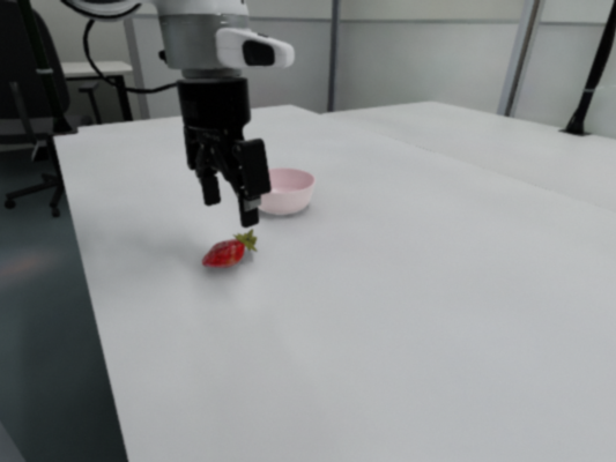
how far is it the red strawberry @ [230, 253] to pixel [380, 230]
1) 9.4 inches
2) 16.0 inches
1)
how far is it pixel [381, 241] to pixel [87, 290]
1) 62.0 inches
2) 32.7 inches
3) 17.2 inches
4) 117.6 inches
1)
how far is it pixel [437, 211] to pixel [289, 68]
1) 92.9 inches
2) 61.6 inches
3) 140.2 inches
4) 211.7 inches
2)
